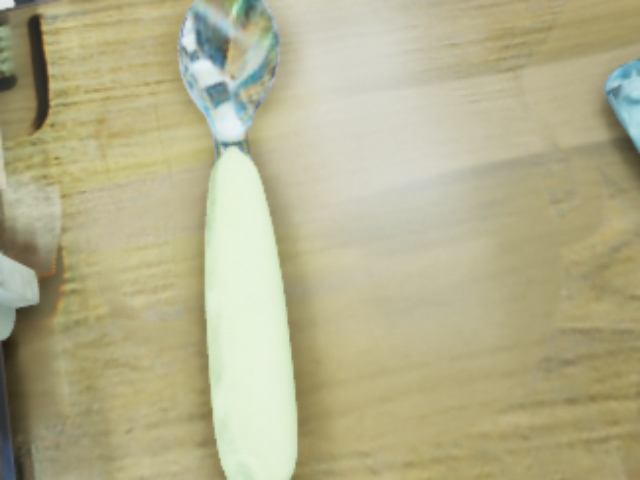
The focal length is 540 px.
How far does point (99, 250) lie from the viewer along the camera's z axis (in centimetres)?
15.1

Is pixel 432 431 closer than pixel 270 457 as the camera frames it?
No

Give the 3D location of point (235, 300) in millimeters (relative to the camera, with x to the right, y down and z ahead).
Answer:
(-22, 15, 139)

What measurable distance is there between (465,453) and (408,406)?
0.061 ft

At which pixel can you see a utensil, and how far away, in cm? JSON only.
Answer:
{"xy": [213, 28], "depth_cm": 16.4}

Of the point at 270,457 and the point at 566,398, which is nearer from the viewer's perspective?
the point at 270,457

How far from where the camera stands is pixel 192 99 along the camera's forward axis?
0.165 meters

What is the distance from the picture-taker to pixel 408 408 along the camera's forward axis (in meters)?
0.157

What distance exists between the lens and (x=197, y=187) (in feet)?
0.524

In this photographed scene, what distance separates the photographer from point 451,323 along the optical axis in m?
0.164

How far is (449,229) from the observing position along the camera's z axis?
170 millimetres

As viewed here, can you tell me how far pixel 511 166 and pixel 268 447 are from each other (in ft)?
0.362

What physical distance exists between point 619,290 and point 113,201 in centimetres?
14.9

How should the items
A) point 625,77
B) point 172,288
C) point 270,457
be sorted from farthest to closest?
point 625,77 → point 172,288 → point 270,457

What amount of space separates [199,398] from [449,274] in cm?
8.0

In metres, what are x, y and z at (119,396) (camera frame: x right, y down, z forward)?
(-0.056, 0.043, 0.143)

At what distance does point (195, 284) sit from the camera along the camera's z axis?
0.154 metres

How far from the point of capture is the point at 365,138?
0.172 meters
